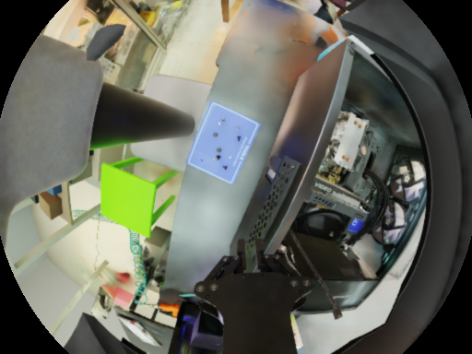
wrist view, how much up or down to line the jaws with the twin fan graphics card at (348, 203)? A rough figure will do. Up 1 centimetre
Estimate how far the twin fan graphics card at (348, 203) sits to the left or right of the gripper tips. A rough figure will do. Right 17 centimetres
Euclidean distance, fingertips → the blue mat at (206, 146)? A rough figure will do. 23 centimetres
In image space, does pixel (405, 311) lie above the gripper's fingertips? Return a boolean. False
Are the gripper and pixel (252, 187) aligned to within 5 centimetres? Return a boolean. True
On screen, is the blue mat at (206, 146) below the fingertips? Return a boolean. False
